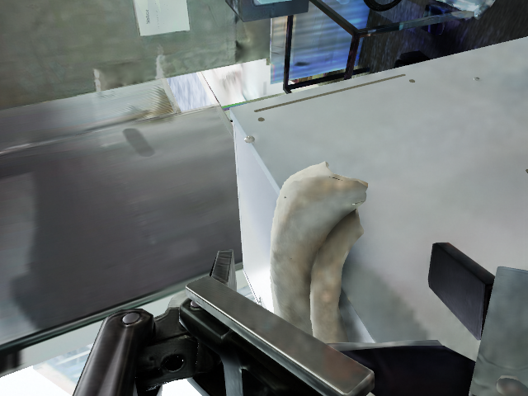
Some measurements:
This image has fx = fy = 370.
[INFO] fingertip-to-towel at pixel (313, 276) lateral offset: 2mm to the left.
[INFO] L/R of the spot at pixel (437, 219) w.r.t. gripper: Right.
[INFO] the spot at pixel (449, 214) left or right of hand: Right.
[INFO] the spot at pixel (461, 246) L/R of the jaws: Right.
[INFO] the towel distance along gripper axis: 21mm.
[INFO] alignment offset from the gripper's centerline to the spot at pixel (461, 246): 86mm to the right; 17mm down.
